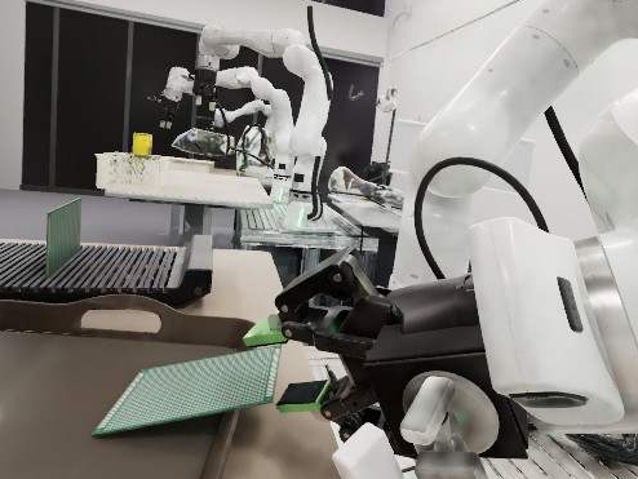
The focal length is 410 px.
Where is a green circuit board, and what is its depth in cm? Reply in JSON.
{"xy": [204, 387], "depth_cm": 30.4}
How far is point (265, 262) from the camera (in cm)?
71.8
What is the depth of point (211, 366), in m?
0.336
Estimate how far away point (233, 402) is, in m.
0.281
